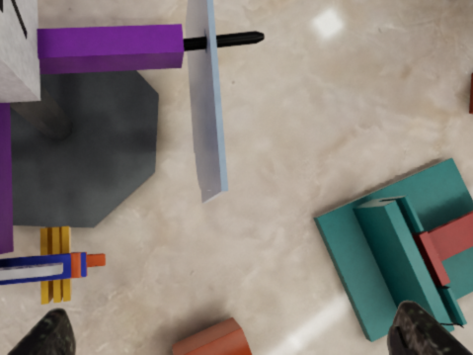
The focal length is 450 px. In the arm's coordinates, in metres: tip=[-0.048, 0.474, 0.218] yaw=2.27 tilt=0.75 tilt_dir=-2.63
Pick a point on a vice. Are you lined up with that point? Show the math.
Vice: pixel (387, 226)
Spot straight below the gripper: (175, 251)
Error right in the image ≈ 0.157 m
Error up in the image ≈ 0.014 m
Image right, in the arm's axes = (cos(yaw), sin(yaw)) = (cos(2.27), sin(2.27)) = (-0.644, 0.765)
Image up, in the arm's axes = (-sin(yaw), cos(yaw)) = (-0.765, -0.644)
Move = error right · image right + error up · image up = 0.157 · (-0.644, 0.765) + 0.014 · (-0.765, -0.644) = (-0.112, 0.111) m
Goal = tip + move = (-0.048, 0.474) + (-0.112, 0.111) = (-0.160, 0.585) m
Distance to move = √((-0.112)² + 0.111²) = 0.158 m
Lined up (within 0.02 m)? 0.158 ≥ 0.02, so no
